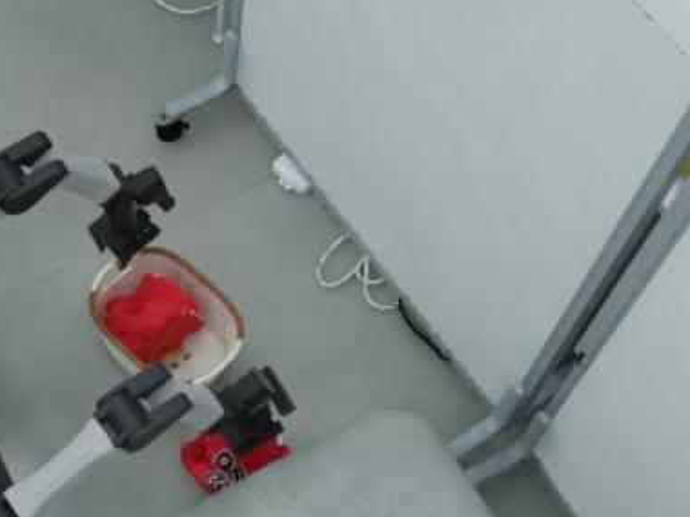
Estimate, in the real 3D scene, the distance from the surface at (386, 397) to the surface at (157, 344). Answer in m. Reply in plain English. That's roughly 0.48 metres.
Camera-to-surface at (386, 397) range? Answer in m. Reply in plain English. Around 2.99 metres.
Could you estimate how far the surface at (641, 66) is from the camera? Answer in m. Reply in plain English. 2.00 metres, roughly.
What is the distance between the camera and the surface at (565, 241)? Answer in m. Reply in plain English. 2.39 metres.
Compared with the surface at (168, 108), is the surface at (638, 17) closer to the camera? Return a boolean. true
